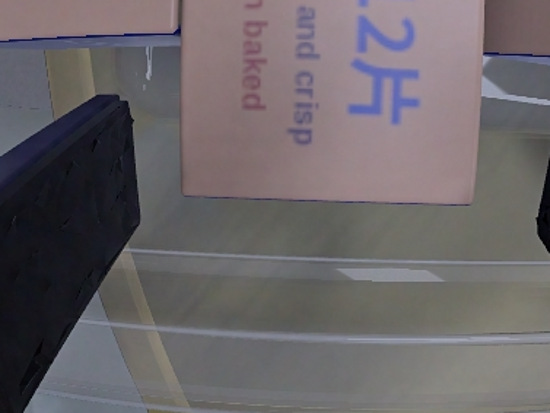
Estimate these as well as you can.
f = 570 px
the depth at the spot at pixel (215, 51)?
(A) 9.8cm
(B) 18.9cm
-> (A)
How much extra depth does the spot at pixel (199, 51) have over the spot at pixel (82, 261)? Measure in cm.
-> 2.5cm.
distance camera the spot at pixel (477, 91)
(A) 9.6cm
(B) 4.4cm
(C) 14.0cm
(D) 6.5cm
-> (A)
The spot at pixel (436, 89) is how far from the camera?
(A) 9.6cm
(B) 14.0cm
-> (A)
